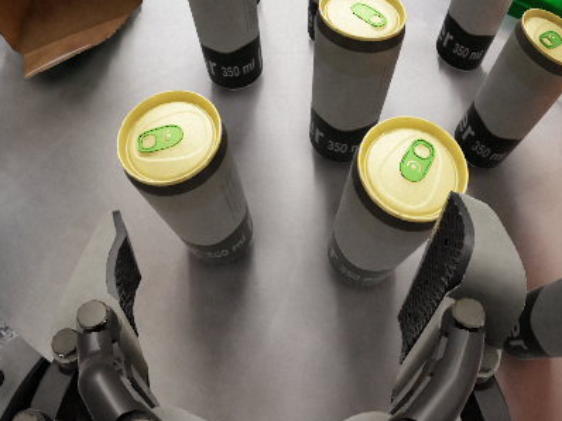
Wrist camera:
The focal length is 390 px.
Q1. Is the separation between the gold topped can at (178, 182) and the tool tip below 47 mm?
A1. no

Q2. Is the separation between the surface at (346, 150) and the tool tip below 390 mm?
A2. yes

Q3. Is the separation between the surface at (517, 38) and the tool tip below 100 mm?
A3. no

